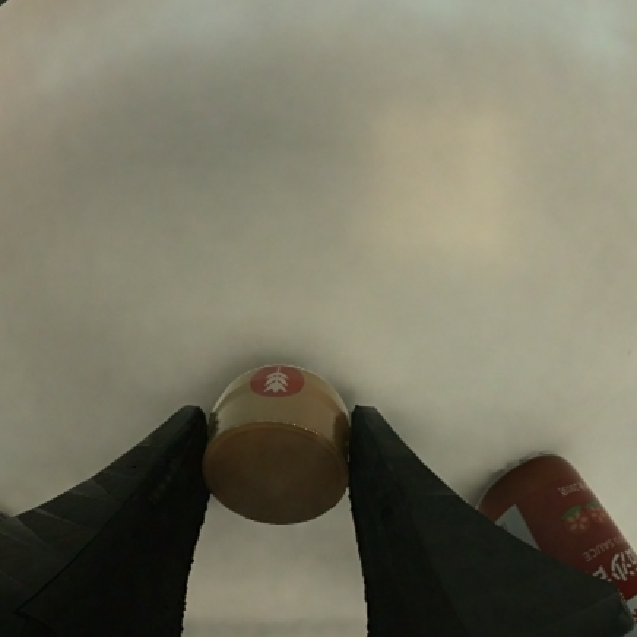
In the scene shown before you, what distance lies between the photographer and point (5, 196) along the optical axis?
0.217ft

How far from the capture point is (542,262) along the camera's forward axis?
0.268 feet

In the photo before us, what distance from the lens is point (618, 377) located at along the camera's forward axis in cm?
9.8

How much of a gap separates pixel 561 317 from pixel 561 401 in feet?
0.11

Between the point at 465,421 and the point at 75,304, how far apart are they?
4.90 inches

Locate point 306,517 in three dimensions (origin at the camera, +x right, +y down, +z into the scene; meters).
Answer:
(-0.003, 0.047, 0.070)

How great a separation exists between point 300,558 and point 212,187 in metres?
0.15

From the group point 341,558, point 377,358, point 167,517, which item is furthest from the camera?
point 341,558

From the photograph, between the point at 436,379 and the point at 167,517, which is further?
the point at 436,379

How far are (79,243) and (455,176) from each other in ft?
0.32

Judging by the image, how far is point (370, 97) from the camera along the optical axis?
67mm

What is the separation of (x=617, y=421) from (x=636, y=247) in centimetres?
8.0

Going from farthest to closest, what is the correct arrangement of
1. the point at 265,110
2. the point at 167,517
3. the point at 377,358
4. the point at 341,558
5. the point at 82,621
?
the point at 341,558 > the point at 377,358 > the point at 265,110 > the point at 167,517 > the point at 82,621

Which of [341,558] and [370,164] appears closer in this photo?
[370,164]

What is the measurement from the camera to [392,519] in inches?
1.59

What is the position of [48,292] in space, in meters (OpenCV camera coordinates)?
(-0.079, -0.010, 0.078)

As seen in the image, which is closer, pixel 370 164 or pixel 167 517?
pixel 167 517

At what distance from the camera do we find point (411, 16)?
59mm

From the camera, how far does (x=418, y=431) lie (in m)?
0.10

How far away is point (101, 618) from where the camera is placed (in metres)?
0.02

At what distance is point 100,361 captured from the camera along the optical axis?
0.09 meters

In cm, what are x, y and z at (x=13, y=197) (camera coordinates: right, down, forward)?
(-8.9, -3.9, 6.7)

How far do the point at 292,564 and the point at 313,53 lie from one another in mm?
184
